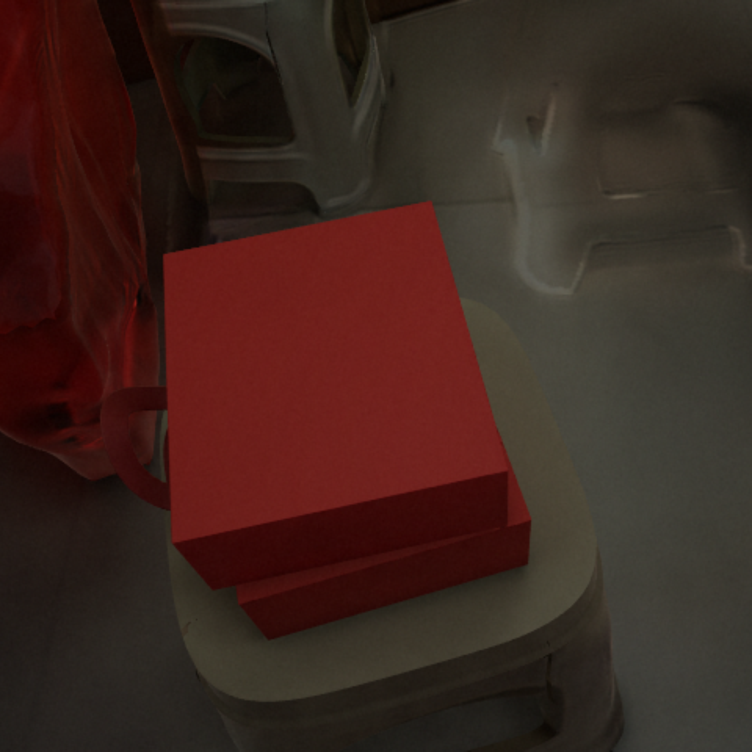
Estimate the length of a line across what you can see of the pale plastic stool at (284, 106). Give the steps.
Actual span ≈ 25.3 cm
Edge pixels: (166, 106), (383, 106)
Apparent span = 383 - 166 = 217 px
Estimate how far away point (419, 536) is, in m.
0.381
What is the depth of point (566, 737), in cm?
57.5
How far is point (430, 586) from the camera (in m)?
0.427
